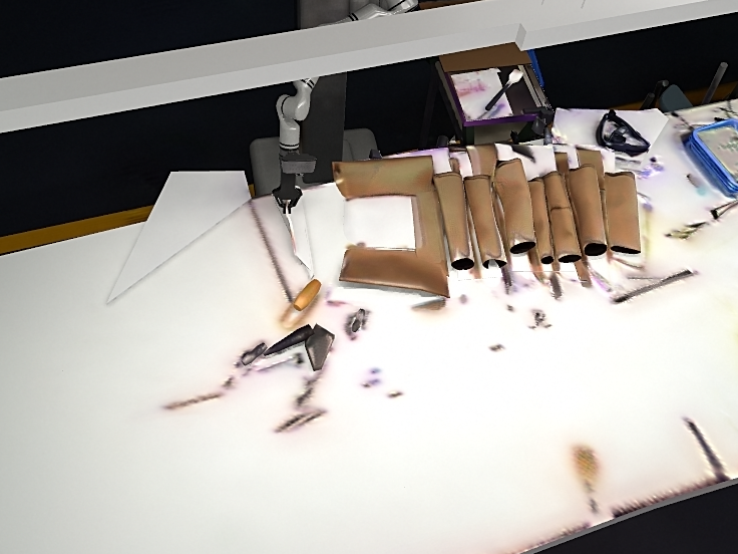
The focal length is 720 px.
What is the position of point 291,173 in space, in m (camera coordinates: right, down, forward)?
(-0.222, -0.297, 2.077)

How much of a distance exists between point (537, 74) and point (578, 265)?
0.99 meters

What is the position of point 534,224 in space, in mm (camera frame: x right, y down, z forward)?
(530, -168, 2312)

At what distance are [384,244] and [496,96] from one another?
2.248 ft

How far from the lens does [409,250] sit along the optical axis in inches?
89.86

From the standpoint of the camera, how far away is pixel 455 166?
2427 mm

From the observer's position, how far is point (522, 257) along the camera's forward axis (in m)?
2.29

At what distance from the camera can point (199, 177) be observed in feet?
7.80

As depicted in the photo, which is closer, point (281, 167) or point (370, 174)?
point (281, 167)

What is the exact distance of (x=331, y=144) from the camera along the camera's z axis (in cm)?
276.8

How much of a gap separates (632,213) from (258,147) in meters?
1.55

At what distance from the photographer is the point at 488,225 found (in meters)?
2.27

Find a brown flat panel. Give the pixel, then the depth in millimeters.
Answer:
(368, 261), 2234 millimeters

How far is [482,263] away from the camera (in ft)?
7.33

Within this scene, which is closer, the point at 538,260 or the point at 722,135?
the point at 538,260

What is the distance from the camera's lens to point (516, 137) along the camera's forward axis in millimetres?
2488

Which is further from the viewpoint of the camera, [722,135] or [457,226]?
[722,135]

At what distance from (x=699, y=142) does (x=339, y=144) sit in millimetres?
1293
